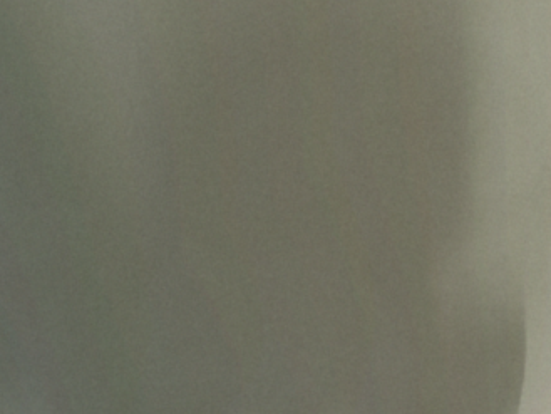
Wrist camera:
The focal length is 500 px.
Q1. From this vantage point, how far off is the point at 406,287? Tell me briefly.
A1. Roughly 14.5 cm from the viewpoint.

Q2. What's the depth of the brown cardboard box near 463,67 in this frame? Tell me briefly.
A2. Estimated at 13.9 cm.

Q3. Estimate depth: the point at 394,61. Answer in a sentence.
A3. The camera is 13.8 cm from the point at 394,61.

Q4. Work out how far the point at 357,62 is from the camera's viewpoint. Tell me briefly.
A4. About 13.8 cm from the camera.

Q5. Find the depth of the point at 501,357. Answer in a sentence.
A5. It's about 14.7 cm away.

